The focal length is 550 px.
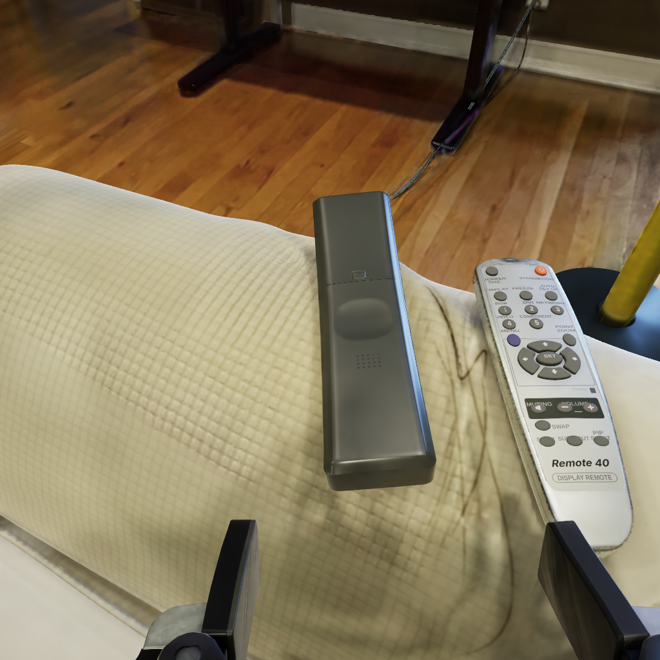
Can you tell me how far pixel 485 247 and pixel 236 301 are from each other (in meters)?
1.17

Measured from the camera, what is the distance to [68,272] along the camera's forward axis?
355 millimetres

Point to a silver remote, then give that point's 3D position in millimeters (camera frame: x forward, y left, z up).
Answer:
(572,468), at (233, -103, -59)

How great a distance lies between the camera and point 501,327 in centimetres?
28.2

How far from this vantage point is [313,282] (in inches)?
13.17

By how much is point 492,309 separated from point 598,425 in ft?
0.26

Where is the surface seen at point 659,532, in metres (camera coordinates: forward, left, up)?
(0.246, -0.148, -0.091)

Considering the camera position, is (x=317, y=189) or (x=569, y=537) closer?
(x=569, y=537)

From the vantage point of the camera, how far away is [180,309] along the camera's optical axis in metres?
0.33

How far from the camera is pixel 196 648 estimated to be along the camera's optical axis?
0.344 ft

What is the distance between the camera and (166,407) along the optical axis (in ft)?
1.03

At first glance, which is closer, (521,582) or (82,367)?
(521,582)

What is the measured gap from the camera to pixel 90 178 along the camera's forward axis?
5.258 feet

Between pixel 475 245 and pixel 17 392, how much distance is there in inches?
47.91

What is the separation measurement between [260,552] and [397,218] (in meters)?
1.26

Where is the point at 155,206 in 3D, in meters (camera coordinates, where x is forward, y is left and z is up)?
(0.404, 0.129, 0.091)

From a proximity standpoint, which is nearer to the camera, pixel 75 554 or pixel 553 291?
pixel 553 291

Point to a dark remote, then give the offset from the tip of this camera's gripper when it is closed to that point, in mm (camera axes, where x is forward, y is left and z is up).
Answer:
(354,222), offset (171, 4, 120)

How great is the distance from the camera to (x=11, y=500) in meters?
0.40
